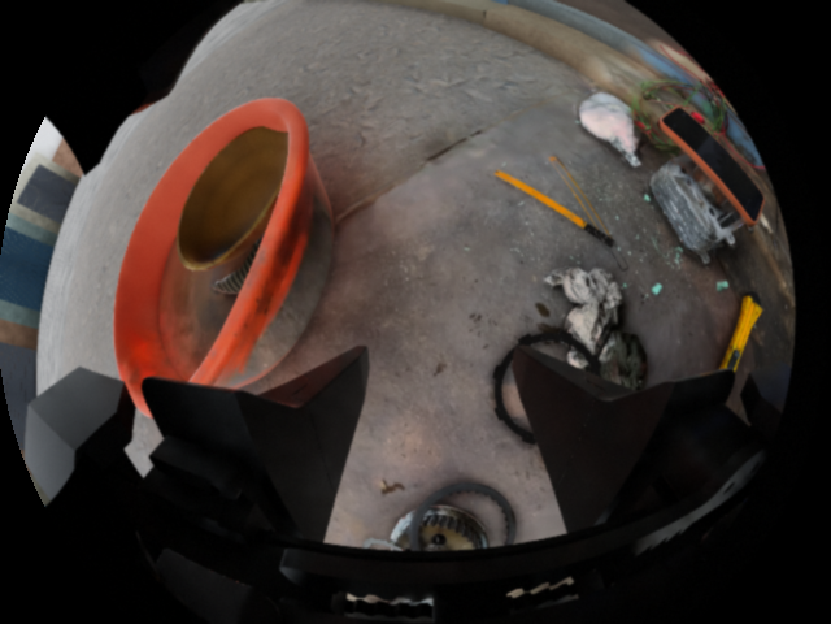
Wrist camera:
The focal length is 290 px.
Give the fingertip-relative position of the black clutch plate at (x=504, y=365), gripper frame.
79mm to the right, 93mm down and 154mm forward
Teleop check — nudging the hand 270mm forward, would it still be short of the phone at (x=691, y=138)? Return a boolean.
false
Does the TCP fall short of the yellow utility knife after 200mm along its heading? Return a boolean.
false
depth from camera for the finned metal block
206mm
